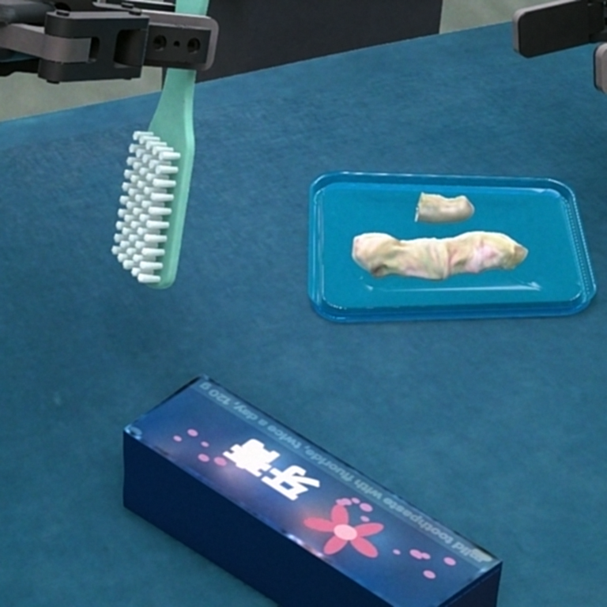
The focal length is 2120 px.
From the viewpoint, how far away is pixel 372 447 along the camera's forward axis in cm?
94.6

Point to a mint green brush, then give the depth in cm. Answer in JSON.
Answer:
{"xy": [171, 132], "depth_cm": 89.6}

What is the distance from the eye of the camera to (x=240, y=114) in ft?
3.802

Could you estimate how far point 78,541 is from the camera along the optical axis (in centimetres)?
88.8

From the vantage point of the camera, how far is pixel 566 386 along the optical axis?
98.8cm

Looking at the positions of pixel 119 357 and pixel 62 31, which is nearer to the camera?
pixel 62 31

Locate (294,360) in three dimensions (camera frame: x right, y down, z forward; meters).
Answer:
(-0.004, 0.026, 0.992)

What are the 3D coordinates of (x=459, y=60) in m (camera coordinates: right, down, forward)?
(0.090, -0.139, 1.219)

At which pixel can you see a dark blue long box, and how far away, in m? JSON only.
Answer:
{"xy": [242, 521], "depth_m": 0.857}

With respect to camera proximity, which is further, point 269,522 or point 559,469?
point 559,469

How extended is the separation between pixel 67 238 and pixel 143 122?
0.374 feet

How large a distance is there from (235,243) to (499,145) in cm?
17.3

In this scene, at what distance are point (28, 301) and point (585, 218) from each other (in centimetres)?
29.3

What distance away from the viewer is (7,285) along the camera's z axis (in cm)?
102.5

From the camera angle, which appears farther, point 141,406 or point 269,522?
point 141,406

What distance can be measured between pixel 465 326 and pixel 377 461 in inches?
4.34

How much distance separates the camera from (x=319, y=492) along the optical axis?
0.863m

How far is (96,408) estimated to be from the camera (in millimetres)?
956

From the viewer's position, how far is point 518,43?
983mm
